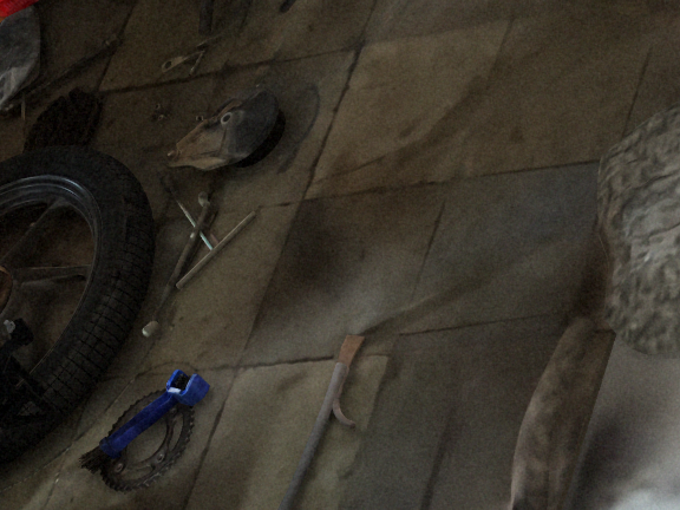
is the plastic bag at <4, 60> further away than 10 meters from cam Answer: No
is the spot at <91, 456> further away than 7.1 meters from cam Answer: No
is the long metal bar at <109, 44> further away than 2 meters from cam Answer: Yes
is the blue cleaning brush at <142, 420> further away than 10 meters from cam Answer: No
